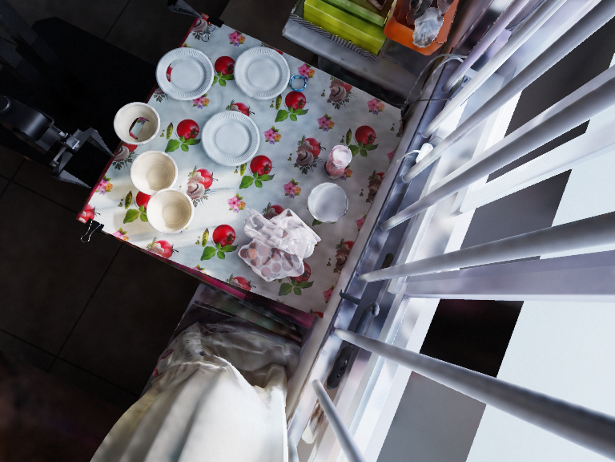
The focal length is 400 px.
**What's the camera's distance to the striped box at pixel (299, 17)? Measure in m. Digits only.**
1.33

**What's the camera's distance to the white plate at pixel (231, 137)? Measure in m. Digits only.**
1.27

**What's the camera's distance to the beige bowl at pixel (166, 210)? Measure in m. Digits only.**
1.21

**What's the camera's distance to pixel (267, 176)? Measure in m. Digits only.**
1.27

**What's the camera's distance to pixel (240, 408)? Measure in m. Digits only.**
0.72

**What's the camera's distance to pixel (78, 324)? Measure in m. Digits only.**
1.80

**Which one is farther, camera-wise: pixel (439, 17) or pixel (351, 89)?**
pixel (351, 89)

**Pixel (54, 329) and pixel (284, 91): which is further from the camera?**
pixel (54, 329)

